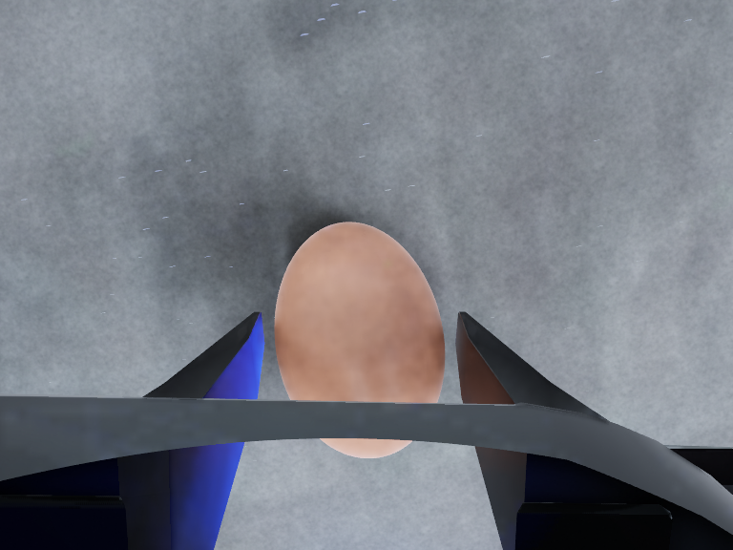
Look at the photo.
Euclidean distance point (38, 301) to the brown egg at (366, 286): 10 centimeters
the brown egg at (366, 286) depth estimate: 13 centimeters
farther from camera (point (635, 301) vs point (310, 270)): point (635, 301)
point (193, 143) z-depth: 17 centimeters
lens-to-point (422, 319) distance: 14 centimeters
lens-to-point (382, 486) distance: 18 centimeters
